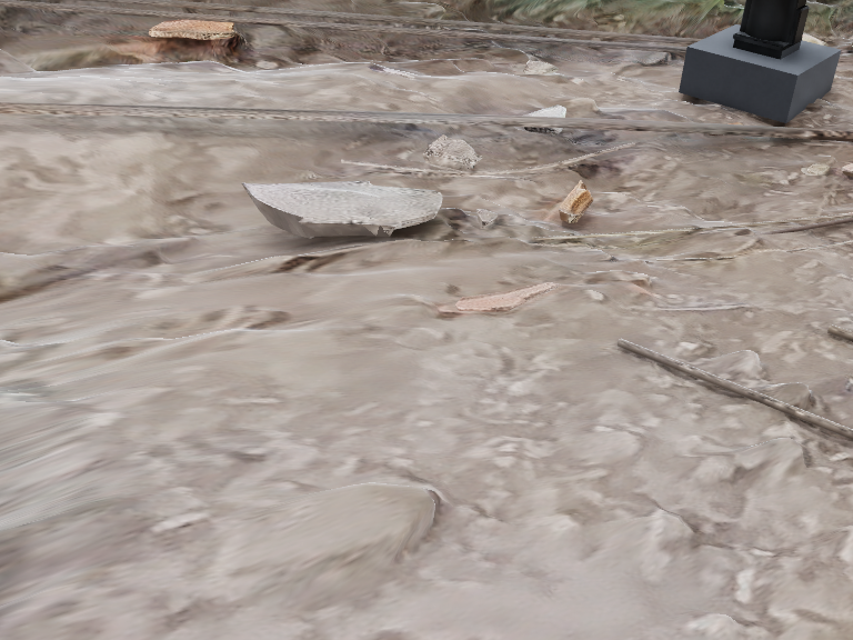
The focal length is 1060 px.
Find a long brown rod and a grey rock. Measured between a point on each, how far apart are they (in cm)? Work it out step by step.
Long brown rod: at (764, 400), depth ≈ 76.0 cm
Grey rock: at (322, 216), depth ≈ 99.9 cm
Difference across the image ≈ 37.5 cm
Depth difference = 99.9 - 76.0 = 23.9 cm
Straight-line distance = sqrt(difference across the image^2 + depth difference^2) = sqrt(37.5^2 + 23.9^2) = 44.5 cm
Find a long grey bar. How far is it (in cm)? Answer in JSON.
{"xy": [173, 113], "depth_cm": 115.5}
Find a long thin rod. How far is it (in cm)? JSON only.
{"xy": [461, 25], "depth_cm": 147.5}
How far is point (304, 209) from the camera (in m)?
1.01
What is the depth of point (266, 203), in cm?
101.4
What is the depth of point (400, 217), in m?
0.99
